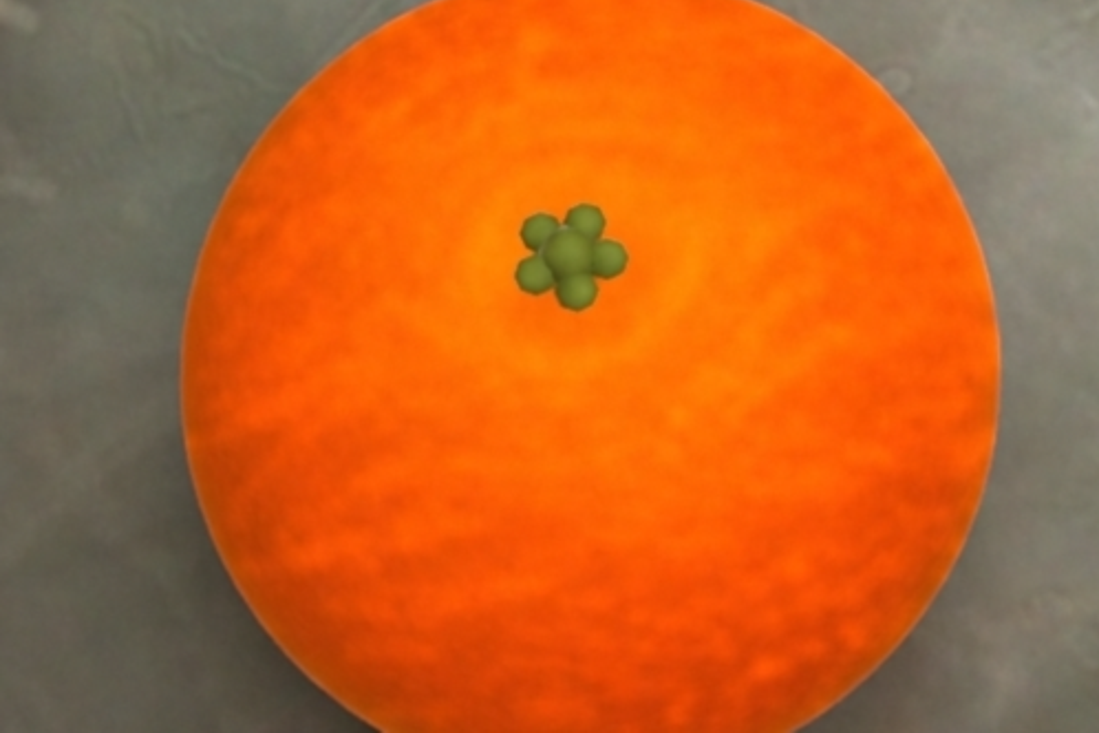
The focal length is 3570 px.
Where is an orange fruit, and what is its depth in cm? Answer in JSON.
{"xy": [610, 261], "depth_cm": 30.5}
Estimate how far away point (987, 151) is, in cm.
38.1
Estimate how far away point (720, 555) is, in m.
0.305
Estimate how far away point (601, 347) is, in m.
0.303
